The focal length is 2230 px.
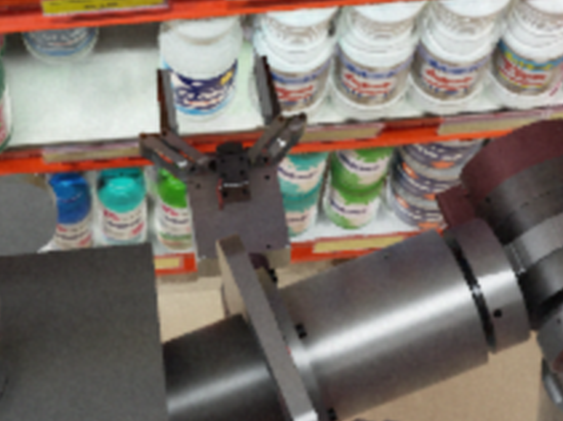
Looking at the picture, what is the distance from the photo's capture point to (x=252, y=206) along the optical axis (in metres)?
1.94

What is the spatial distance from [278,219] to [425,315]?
0.43m

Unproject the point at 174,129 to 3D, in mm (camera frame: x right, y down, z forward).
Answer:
(-95, -73, 1984)

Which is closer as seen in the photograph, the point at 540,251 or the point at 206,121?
the point at 540,251

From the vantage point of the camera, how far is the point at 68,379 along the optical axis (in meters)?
1.44

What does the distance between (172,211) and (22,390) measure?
102.5 cm

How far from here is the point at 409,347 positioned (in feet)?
4.97

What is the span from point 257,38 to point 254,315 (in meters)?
0.67

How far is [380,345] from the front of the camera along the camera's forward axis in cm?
151.1

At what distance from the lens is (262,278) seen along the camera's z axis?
5.005 ft

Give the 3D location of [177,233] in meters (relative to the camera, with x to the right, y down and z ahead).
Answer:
(-0.117, 0.026, 2.511)

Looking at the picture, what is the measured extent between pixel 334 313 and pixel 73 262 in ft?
0.60

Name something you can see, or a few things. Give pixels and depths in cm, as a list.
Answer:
- round container (358,201): 249.7 cm

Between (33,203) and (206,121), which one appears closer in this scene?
(33,203)

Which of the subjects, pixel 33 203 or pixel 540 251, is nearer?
pixel 33 203

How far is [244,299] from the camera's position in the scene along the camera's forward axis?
1486 millimetres

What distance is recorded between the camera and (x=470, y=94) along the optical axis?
7.262 feet

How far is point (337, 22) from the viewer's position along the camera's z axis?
212.3 cm
